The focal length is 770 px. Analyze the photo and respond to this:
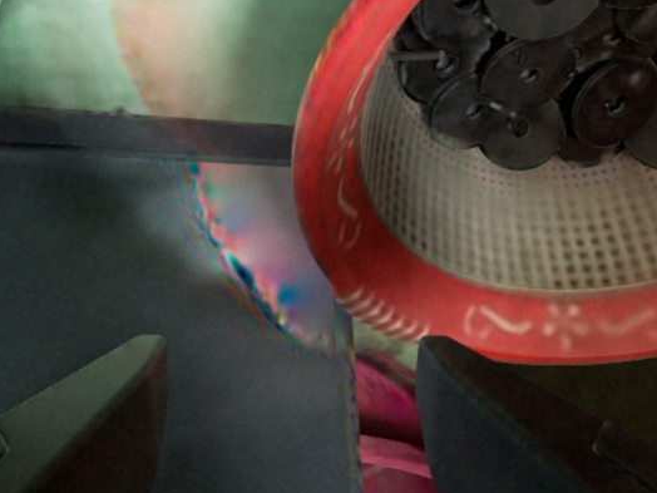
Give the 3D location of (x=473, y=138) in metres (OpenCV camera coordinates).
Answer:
(0.050, -0.037, 0.269)

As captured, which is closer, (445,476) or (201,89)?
(445,476)

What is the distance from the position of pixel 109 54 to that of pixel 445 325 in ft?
0.472

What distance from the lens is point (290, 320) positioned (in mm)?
259

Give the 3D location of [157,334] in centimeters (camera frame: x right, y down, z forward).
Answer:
(-5.5, 2.8, 24.8)

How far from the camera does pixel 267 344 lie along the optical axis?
25.2 centimetres

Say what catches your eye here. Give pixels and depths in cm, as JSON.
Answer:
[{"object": "dark round disc", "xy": [599, 118], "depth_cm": 25.5}]

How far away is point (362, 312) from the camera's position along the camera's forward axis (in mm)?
232

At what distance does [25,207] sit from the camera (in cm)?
27.1

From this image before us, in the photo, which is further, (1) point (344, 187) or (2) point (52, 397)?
(1) point (344, 187)

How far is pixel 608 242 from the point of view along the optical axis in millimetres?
272

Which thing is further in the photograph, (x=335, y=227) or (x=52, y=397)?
(x=335, y=227)

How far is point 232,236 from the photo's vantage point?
27.6 cm

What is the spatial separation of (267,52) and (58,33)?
7.0cm

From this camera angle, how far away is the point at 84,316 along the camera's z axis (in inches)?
9.78

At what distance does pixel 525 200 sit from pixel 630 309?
0.164ft

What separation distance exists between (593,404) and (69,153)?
1.815ft

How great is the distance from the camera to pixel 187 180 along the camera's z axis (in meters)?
0.289
